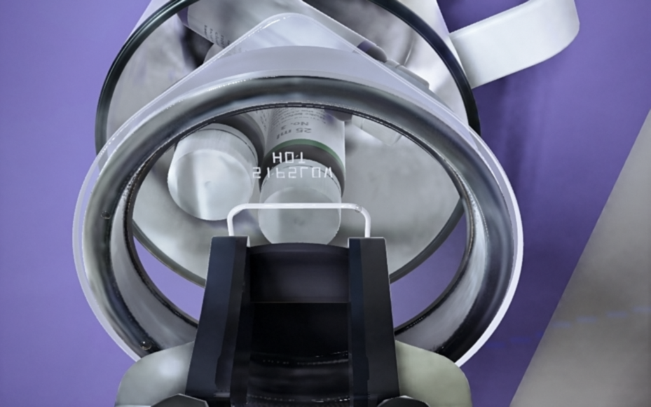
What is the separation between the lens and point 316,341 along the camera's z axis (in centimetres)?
16.1

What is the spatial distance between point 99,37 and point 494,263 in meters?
0.168

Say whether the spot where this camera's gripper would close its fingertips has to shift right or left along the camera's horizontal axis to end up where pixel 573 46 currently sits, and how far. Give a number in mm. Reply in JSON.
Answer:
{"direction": "right", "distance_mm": 90}

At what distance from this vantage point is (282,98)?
0.381 feet

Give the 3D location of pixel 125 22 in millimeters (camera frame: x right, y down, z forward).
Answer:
(-68, -61, 241)

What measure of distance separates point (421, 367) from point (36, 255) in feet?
0.730

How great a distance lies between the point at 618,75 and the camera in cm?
25.1

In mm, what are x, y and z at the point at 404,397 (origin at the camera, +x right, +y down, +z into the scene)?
(12, 30, 110)

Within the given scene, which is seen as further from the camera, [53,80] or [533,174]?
[533,174]

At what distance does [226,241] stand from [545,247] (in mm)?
190

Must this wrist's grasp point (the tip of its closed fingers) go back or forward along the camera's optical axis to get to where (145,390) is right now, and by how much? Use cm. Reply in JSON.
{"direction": "back", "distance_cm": 3.1}

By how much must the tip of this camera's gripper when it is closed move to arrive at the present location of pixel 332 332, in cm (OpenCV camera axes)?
(0.7, 1.5, 1.1)

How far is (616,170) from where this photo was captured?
0.272 meters

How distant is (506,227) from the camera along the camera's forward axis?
131 mm

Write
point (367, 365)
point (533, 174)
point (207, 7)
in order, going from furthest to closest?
point (533, 174) → point (207, 7) → point (367, 365)

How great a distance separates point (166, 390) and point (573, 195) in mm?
206

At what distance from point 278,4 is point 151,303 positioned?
9.5 centimetres

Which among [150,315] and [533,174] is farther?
[533,174]

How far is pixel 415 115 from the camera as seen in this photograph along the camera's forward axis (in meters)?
0.118

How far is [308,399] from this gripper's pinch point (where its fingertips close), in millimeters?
32

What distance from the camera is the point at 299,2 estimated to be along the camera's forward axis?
20.5 cm

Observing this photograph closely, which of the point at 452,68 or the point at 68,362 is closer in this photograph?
the point at 452,68

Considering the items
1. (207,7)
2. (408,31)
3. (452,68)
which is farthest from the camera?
(408,31)

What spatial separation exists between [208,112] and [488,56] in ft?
0.235

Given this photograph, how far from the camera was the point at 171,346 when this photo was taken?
0.151 metres

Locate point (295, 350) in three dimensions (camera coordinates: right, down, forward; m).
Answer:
(-0.007, 0.034, 0.163)

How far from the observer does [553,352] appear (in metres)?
0.332
